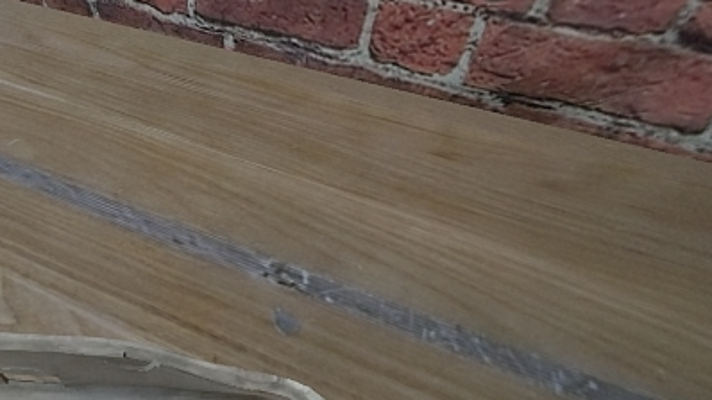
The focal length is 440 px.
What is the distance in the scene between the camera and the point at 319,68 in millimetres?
483

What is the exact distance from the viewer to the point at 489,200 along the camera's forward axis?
1.201 ft

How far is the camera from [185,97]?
0.41m

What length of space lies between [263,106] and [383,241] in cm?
18.9

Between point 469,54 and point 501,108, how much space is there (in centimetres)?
6.3

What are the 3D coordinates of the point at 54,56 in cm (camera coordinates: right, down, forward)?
(-33.7, -16.1, 42.6)

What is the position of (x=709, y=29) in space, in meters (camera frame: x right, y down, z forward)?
(0.248, -0.125, 0.419)

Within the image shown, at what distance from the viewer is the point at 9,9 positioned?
0.49 metres

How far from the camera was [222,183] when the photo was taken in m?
0.33

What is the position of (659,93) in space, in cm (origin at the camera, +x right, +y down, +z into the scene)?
(23.1, -8.4, 44.4)

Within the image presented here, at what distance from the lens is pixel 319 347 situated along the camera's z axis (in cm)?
24.3

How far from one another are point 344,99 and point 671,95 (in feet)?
0.86

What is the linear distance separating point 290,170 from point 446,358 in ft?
0.58

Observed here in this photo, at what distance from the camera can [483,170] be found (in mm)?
394

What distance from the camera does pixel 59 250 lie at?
0.25m

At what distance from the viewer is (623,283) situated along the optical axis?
0.33 m
